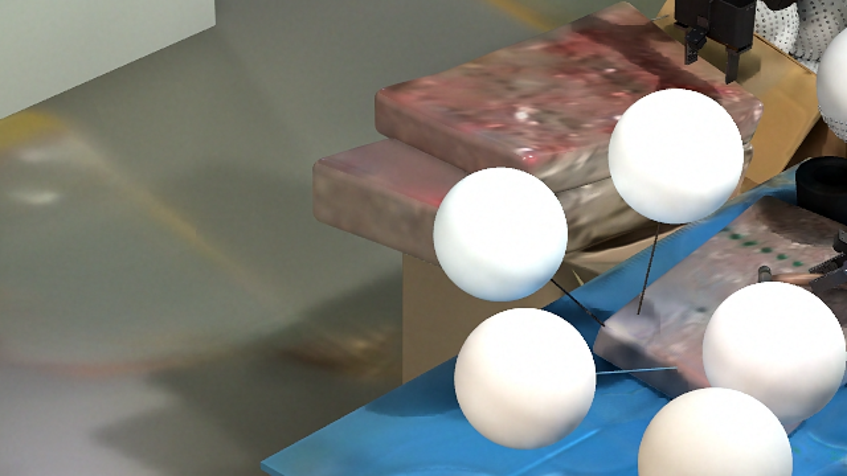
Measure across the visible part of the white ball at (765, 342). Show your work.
Actual size ~ 19.7 cm
Opposite edges: (713, 314), (841, 383)
Apparent size = sqrt((841 - 713)**2 + (383 - 314)**2) = 145 px
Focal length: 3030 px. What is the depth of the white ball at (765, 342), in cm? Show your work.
Depth = focal length * actual size / apparent size = 3030 * 19.7 / 145 = 411.7 cm
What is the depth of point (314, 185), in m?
4.94
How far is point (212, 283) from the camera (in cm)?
597.7
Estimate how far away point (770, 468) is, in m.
3.79
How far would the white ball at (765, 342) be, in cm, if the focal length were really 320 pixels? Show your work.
Depth = focal length * actual size / apparent size = 320 * 19.7 / 145 = 43.5 cm
